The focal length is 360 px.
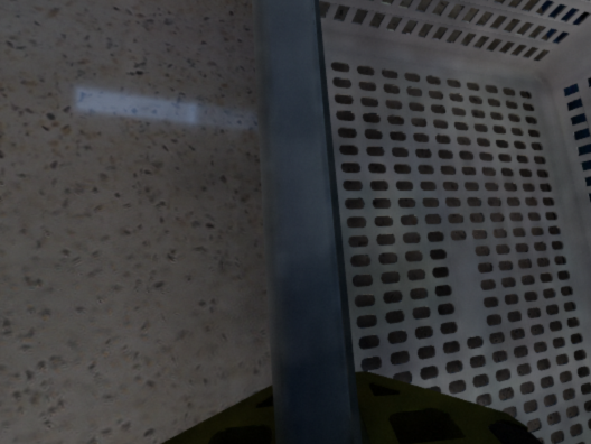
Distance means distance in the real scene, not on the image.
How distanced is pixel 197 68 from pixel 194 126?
0.105 feet

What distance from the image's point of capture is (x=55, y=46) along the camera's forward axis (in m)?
0.169

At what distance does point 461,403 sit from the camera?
2.62 inches

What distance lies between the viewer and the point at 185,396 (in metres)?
0.162

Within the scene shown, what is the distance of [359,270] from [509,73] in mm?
180

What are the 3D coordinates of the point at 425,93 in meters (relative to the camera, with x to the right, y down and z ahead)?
(0.078, -0.077, 0.208)

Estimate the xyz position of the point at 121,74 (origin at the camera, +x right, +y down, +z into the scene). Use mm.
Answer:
(-83, -71, 176)

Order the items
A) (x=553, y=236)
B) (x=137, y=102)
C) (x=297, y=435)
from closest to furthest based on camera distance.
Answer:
(x=297, y=435)
(x=137, y=102)
(x=553, y=236)

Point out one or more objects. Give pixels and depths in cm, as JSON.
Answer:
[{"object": "white basket", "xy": [289, 61], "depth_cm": 6.7}]

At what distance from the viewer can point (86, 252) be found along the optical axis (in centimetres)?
15.9

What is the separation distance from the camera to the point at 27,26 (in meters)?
0.167

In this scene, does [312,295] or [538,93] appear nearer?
[312,295]

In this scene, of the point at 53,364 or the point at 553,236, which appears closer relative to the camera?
the point at 53,364

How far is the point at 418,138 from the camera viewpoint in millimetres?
227

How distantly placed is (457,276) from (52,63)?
22.4cm

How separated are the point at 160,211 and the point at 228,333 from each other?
65 mm

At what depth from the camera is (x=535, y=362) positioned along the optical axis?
200 millimetres

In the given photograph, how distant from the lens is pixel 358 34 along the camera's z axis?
0.628 ft
